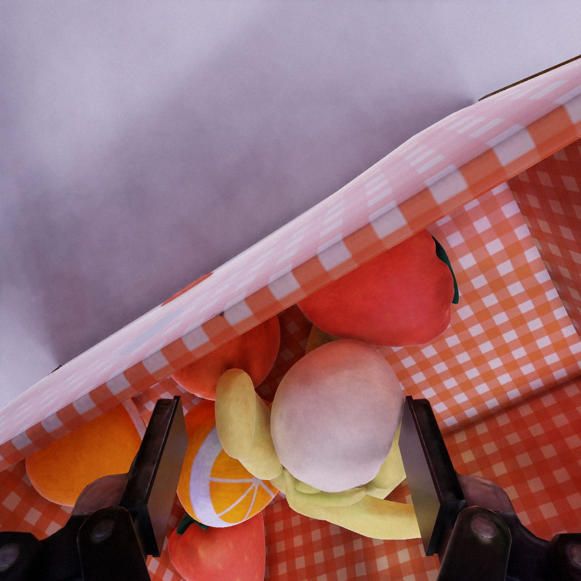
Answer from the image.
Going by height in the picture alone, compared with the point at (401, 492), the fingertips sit higher.
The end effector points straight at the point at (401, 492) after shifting 0.053 meters right and 0.085 meters down.
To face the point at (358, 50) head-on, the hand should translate 0.022 meters right and 0.101 meters up.
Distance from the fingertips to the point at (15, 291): 0.136 meters.
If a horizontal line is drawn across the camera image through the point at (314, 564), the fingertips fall above it.
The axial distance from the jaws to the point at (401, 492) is 0.026 meters.
